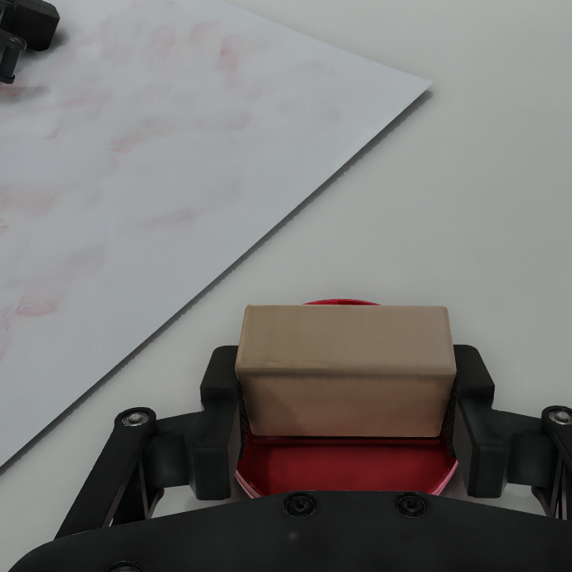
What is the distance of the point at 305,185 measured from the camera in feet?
0.71

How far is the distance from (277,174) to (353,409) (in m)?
0.11

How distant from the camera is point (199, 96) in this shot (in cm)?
25.5

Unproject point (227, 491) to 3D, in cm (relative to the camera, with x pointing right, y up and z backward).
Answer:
(-1.1, -3.8, -11.7)

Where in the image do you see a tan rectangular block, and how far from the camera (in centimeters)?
(373, 401), 13.3 centimeters

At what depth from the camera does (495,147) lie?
0.23 meters

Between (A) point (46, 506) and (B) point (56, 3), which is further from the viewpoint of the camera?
(B) point (56, 3)

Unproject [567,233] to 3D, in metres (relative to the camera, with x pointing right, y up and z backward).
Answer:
(0.095, 0.018, -0.201)

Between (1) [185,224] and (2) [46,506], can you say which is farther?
(1) [185,224]

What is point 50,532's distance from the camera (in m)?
0.15

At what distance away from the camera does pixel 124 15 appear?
0.30 metres

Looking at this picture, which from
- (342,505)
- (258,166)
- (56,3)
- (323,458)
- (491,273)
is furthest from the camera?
(56,3)

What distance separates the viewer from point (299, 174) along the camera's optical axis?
0.727ft

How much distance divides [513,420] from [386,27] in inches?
9.01

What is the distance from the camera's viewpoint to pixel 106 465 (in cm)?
10.5

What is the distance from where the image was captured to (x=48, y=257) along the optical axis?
203 mm

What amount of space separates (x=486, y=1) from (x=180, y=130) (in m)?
0.18

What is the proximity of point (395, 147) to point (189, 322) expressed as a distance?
106 millimetres
